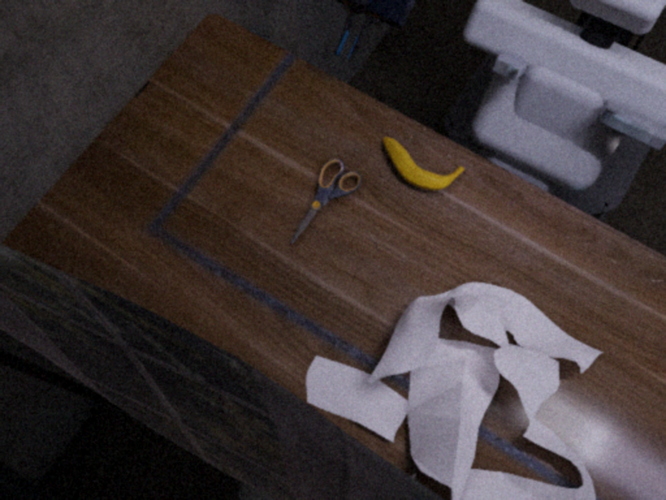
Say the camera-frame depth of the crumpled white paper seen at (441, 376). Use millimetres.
1097

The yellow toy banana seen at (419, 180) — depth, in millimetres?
1231

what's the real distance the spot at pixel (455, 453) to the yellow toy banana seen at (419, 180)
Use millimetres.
507

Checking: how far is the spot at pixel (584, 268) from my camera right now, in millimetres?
1190

